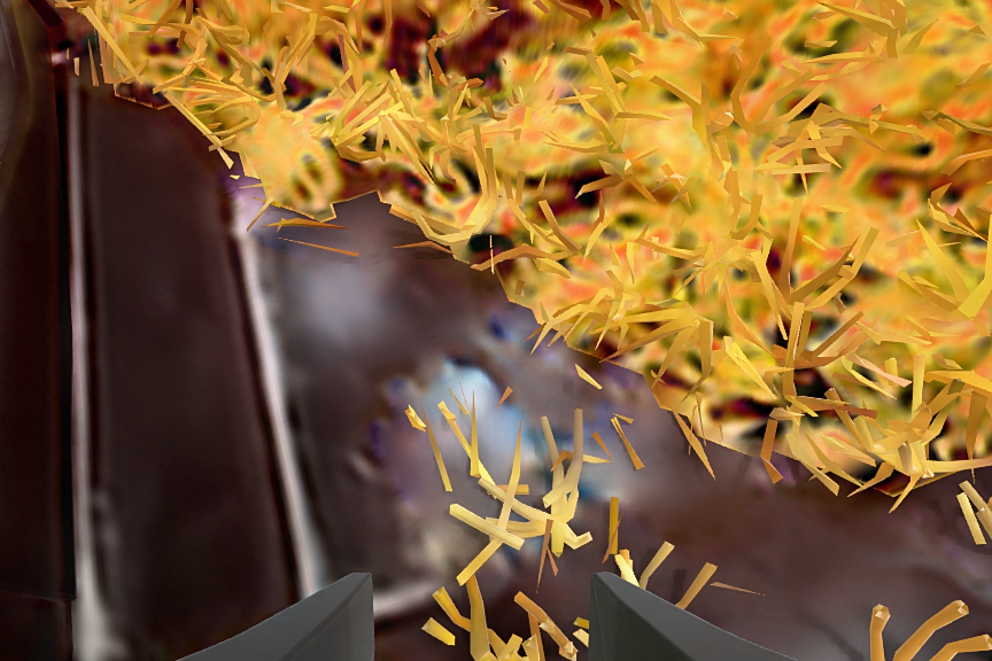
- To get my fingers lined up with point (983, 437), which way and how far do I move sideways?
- right by 95 mm
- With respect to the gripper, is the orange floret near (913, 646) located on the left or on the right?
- right
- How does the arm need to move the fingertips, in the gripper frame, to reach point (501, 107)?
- right by 6 mm / up by 79 mm / forward by 96 mm
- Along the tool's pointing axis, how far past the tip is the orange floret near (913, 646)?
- 13 mm
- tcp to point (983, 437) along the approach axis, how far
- 37 mm
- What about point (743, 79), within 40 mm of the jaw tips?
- no
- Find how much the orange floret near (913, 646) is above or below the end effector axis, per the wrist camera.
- down by 15 mm
